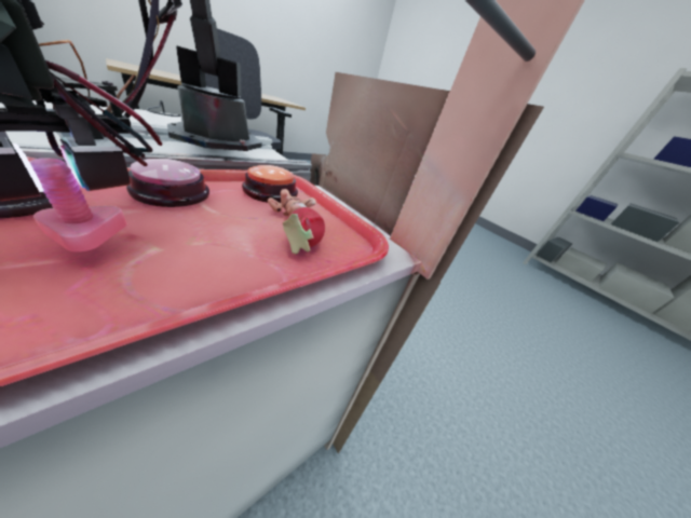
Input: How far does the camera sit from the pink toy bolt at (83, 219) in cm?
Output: Approximately 17.9 cm.
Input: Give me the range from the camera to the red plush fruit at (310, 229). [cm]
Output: I'd say 24.7 cm.
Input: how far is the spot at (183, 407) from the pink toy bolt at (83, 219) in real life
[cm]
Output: Somewhere around 16.8 cm.
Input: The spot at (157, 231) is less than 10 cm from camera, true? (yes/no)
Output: no
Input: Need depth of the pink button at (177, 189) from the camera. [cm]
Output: Estimated at 28.1 cm.
